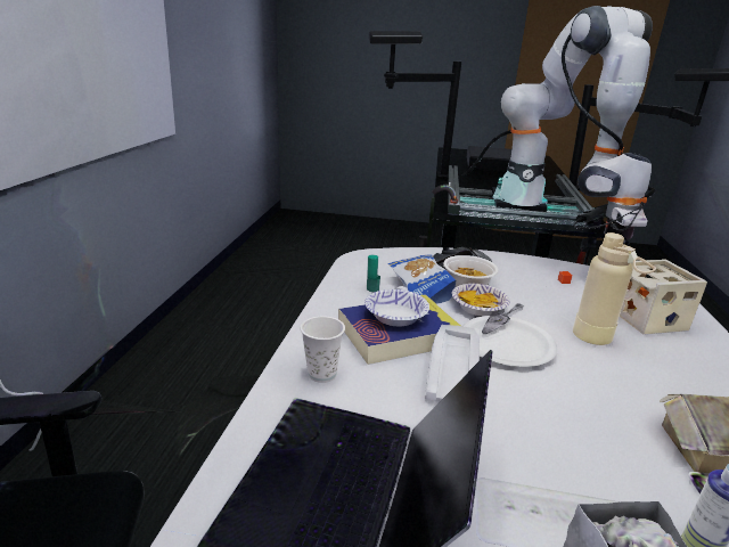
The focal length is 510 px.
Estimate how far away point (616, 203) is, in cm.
142.5
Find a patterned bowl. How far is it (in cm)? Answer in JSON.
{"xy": [474, 310], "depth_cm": 132.0}
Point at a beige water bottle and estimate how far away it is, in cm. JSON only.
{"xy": [599, 310], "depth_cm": 120.0}
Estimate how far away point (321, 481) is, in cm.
80.1
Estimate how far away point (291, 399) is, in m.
1.00
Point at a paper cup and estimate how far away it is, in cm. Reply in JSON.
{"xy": [327, 332], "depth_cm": 107.4}
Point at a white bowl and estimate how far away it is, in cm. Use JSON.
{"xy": [481, 263], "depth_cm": 152.7}
